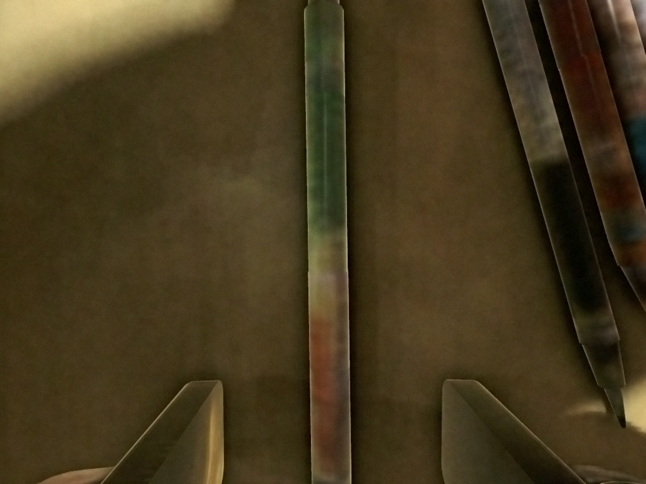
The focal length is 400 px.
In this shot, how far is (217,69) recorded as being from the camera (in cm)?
8.8

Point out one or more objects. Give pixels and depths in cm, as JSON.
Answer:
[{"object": "multicoloured pencil", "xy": [329, 84], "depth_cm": 8.0}, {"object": "black-white pen", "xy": [605, 358], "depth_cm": 8.4}]

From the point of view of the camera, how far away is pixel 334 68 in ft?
0.265

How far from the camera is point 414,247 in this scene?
8.9 cm

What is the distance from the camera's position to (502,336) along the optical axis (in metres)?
0.090

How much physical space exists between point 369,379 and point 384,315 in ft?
0.049

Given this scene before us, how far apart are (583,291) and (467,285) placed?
2.3 cm

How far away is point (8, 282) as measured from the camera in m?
0.088

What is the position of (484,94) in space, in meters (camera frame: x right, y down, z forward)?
(0.036, -0.033, 0.089)

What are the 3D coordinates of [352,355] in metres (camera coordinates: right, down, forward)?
(0.007, 0.026, 0.090)

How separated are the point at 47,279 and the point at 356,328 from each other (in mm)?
70

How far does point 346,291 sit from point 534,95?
5.6cm

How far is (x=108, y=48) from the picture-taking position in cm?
8.8

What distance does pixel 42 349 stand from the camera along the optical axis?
0.291 feet

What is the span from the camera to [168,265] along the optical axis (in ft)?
0.291
